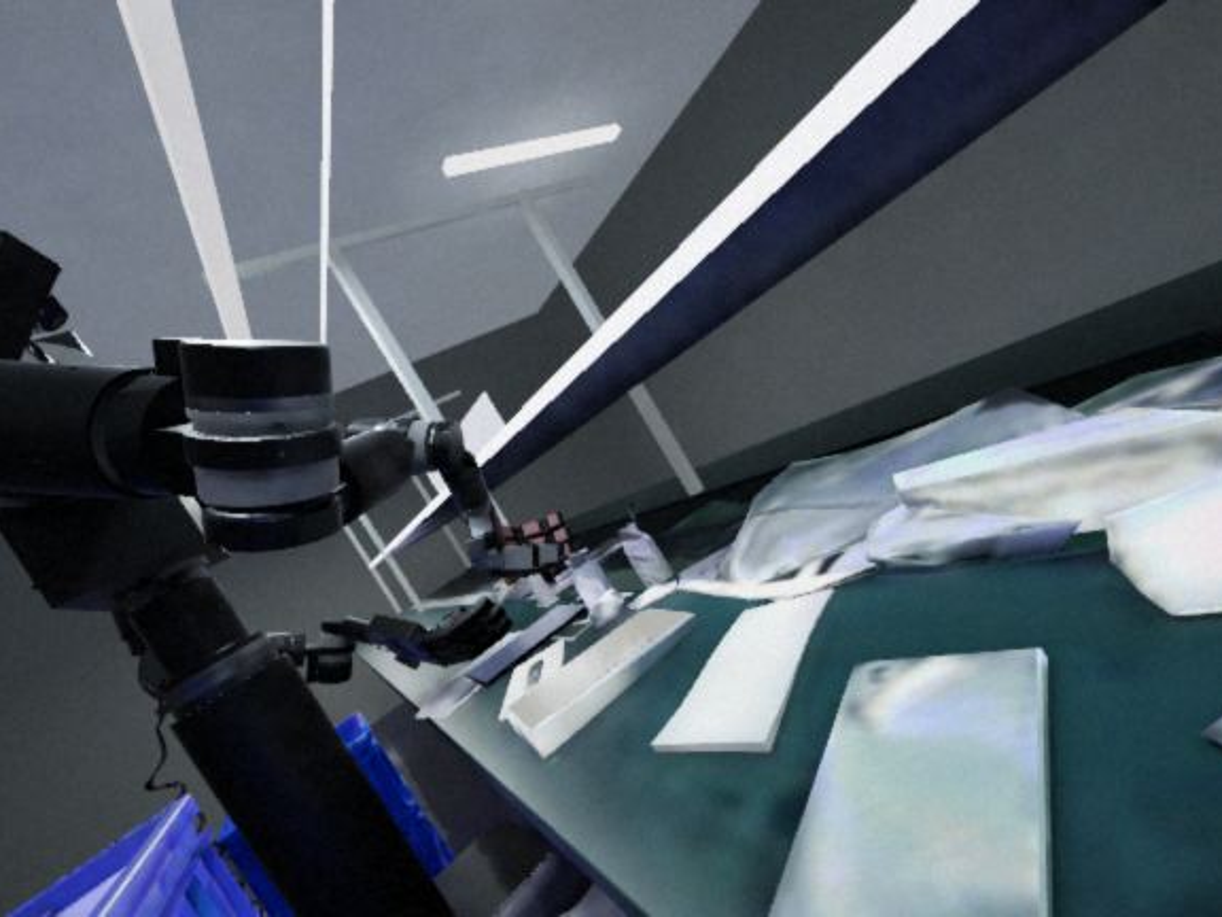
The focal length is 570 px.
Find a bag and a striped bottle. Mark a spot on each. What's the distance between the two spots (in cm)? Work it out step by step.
Bag: pixel (894, 538), depth ≈ 56.7 cm
Striped bottle: pixel (592, 580), depth ≈ 97.5 cm
Difference in the image plane ≈ 35.8 cm
Depth difference = 97.5 − 56.7 = 40.8 cm
Straight-line distance = √(difference in the image plane² + depth difference²) = √(35.8² + 40.8²) = 54.3 cm
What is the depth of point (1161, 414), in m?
0.430
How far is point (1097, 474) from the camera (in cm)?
45.3
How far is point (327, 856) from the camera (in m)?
0.842
